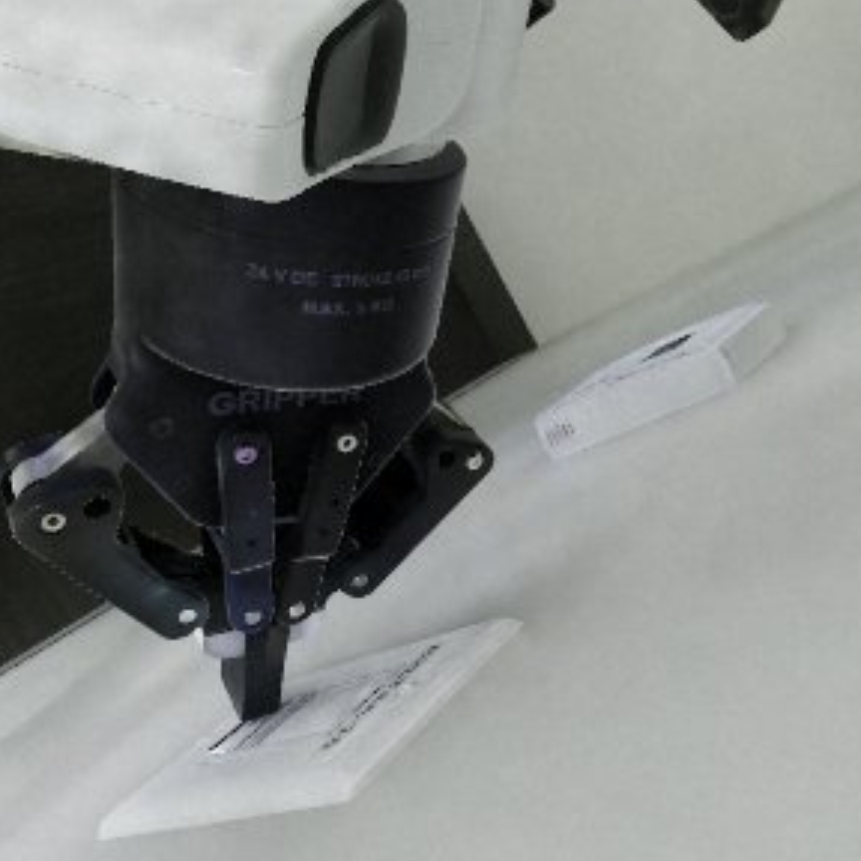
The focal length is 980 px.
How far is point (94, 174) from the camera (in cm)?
154.5
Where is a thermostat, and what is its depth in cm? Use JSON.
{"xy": [590, 414], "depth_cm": 49.6}
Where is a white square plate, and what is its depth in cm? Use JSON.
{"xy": [333, 718], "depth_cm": 25.2}
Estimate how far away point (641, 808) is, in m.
0.15
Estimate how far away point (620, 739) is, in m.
0.17
